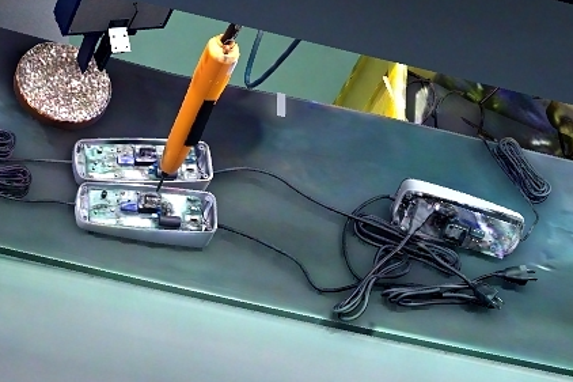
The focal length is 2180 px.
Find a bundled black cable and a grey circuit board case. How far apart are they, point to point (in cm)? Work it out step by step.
Bundled black cable: pixel (365, 288), depth: about 299.5 cm
Grey circuit board case: pixel (140, 163), depth: about 299.6 cm
Gap across the image: about 35.3 cm
Depth gap = 299.6 - 299.5 = 0.1 cm
Straight-line distance = sqrt(gap across the image^2 + depth gap^2) = sqrt(35.3^2 + 0.1^2) = 35.3 cm
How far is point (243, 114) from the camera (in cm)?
315.4
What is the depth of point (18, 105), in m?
3.037
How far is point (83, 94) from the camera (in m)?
3.057
